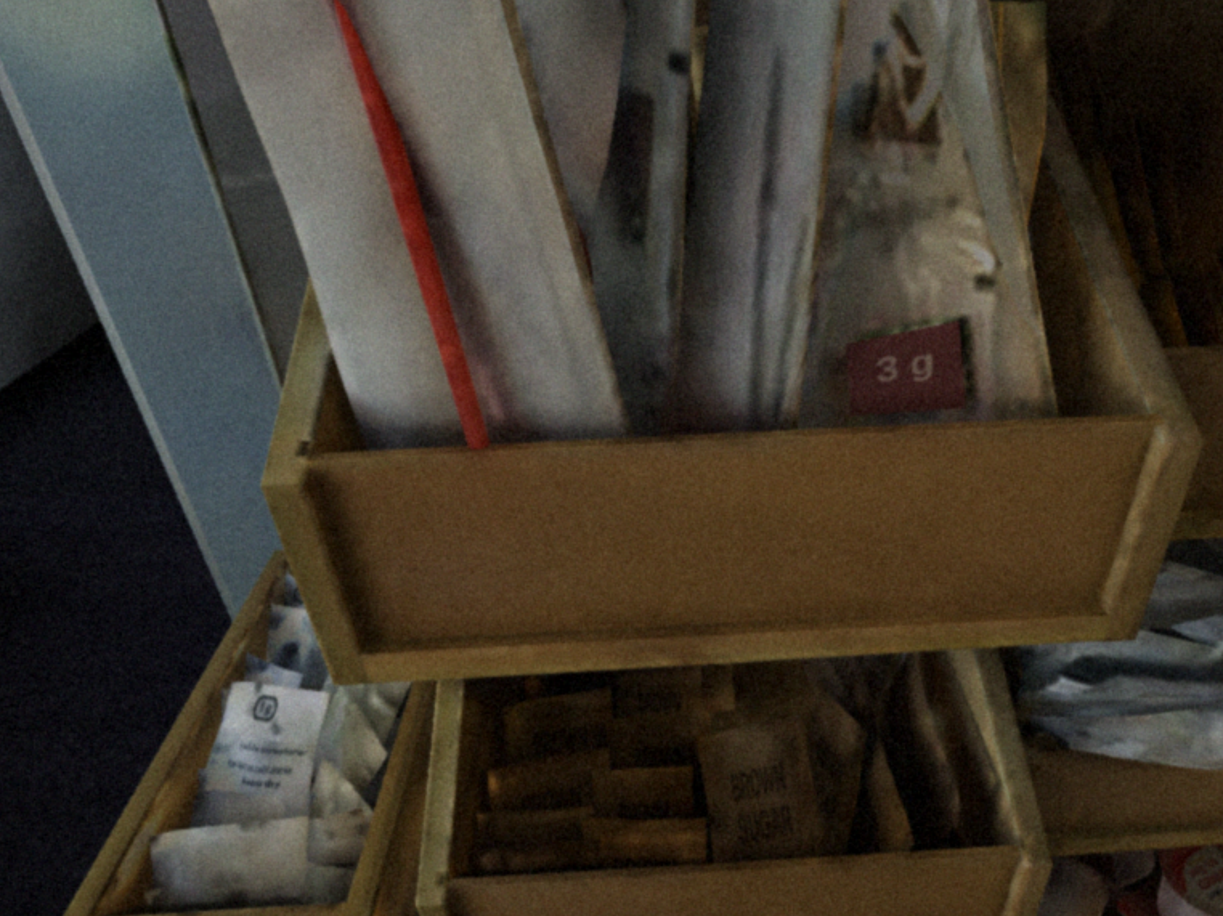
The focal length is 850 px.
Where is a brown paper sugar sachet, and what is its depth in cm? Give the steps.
Position in the image: (769, 754)
Endpoints: (707, 805), (813, 785)
Size in pixels = sqrt((813 - 707)^2 + (805 - 785)^2) = 108 px
Actual size ≈ 3.0 cm
Depth = focal length * actual size / size in pixels = 850 * 3.0 / 108 = 23.6 cm
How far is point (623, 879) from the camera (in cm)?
21.9
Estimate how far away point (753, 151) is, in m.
0.13
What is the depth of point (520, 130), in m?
0.11
